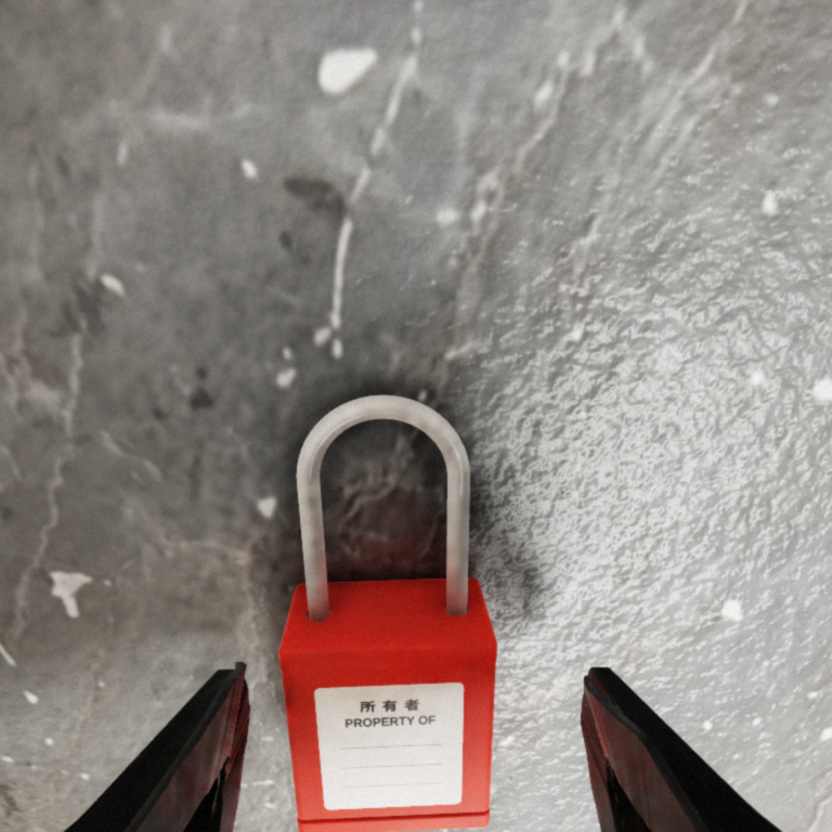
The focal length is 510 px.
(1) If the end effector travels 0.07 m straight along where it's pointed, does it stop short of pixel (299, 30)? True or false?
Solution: false
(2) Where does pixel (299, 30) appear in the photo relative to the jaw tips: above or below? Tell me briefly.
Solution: Pixel (299, 30) appears above the jaw tips in the photo.
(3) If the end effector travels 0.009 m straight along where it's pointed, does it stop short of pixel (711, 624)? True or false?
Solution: true
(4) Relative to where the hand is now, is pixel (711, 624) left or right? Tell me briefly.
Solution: Right, that's it.
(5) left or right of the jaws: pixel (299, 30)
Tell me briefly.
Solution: Confirmed: left.
